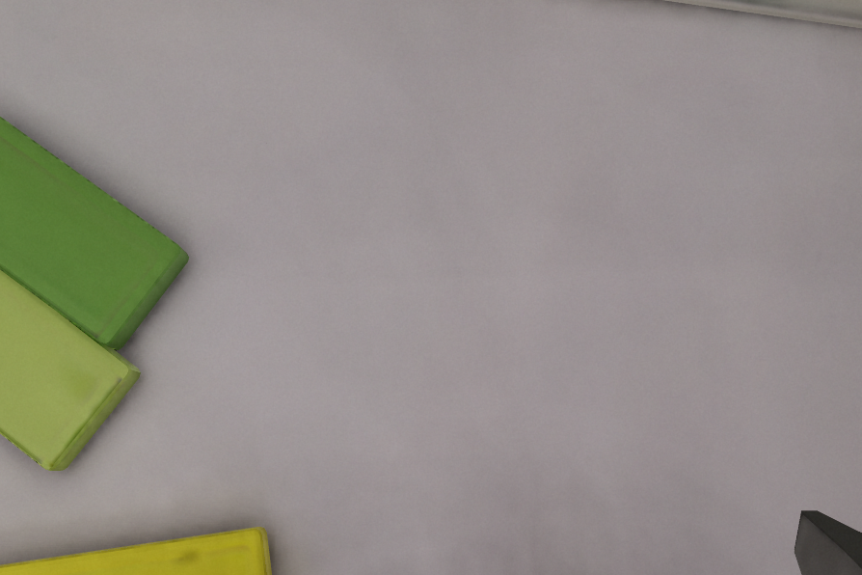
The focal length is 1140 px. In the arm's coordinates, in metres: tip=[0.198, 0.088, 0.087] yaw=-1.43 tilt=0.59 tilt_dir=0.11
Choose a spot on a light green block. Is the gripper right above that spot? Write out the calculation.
Light green block: at (71, 385)
Where the gripper would land: (387, 488)
Offset right in the picture ~ -0.073 m
Offset up in the picture ~ 0.024 m
Picture right, in the arm's axes = (cos(yaw), sin(yaw)) = (cos(-1.43), sin(-1.43)) = (0.140, -0.990)
Picture up, in the arm's axes = (-sin(yaw), cos(yaw)) = (0.990, 0.140)
Move = offset right * picture right + offset up * picture up = -0.073 * (0.140, -0.990) + 0.024 * (0.990, 0.140) = (0.014, 0.076) m
New position = tip + move = (0.198, 0.088) + (0.014, 0.076) = (0.212, 0.164) m
Distance to move = sqrt(0.014**2 + 0.076**2) = 0.077 m
Lined up (within 0.02 m)? 0.077 >= 0.02, so no
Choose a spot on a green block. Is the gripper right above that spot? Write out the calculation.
Green block: at (53, 254)
Where the gripper would land: (387, 488)
Offset right in the picture ~ -0.079 m
Offset up in the picture ~ 0.055 m
Picture right, in the arm's axes = (cos(yaw), sin(yaw)) = (cos(-1.43), sin(-1.43)) = (0.140, -0.990)
Picture up, in the arm's axes = (-sin(yaw), cos(yaw)) = (0.990, 0.140)
Move = offset right * picture right + offset up * picture up = -0.079 * (0.140, -0.990) + 0.055 * (0.990, 0.140) = (0.043, 0.086) m
New position = tip + move = (0.198, 0.088) + (0.043, 0.086) = (0.241, 0.174) m
Distance to move = sqrt(0.043**2 + 0.086**2) = 0.096 m
Lined up (within 0.02 m)? 0.096 >= 0.02, so no
